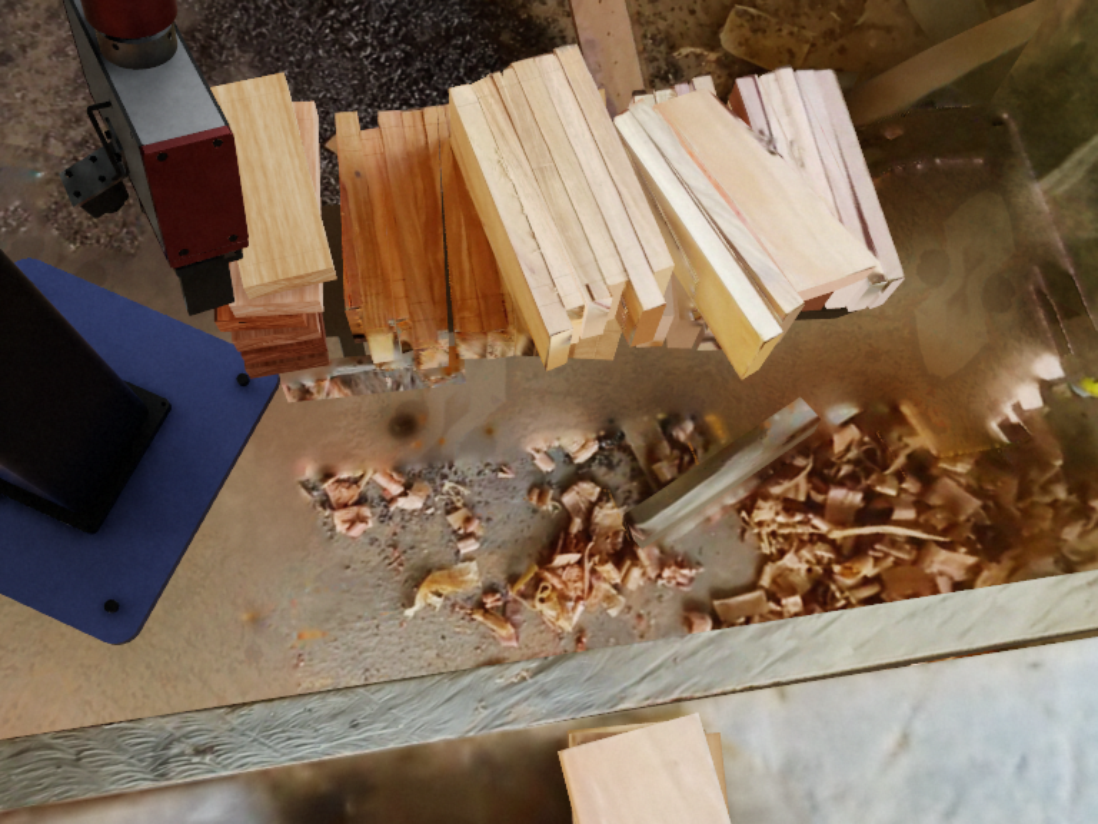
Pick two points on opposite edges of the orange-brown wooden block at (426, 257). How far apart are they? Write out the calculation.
Real span ≈ 25.0 cm
Edge pixels: (419, 107), (432, 367)
Span in pixels = sqrt((432 - 419)^2 + (367 - 107)^2) = 260 px
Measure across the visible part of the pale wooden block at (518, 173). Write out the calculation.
Real span ≈ 24.0 cm
Edge pixels: (481, 78), (580, 330)
Span in pixels = sqrt((580 - 481)^2 + (330 - 78)^2) = 271 px
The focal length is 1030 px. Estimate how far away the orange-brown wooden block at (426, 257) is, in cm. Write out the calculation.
Distance from the camera = focal length * real span / span in pixels = 1030 * 25.0 / 260 = 99.0 cm
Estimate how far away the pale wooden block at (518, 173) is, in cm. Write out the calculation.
Distance from the camera = focal length * real span / span in pixels = 1030 * 24.0 / 271 = 91.2 cm
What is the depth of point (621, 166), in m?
0.884
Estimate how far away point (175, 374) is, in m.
1.404
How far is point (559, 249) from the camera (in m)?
0.855
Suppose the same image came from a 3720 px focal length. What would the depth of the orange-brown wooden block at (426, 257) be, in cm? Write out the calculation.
Distance from the camera = focal length * real span / span in pixels = 3720 * 25.0 / 260 = 357.7 cm
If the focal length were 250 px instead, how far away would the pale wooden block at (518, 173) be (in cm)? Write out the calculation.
Distance from the camera = focal length * real span / span in pixels = 250 * 24.0 / 271 = 22.1 cm
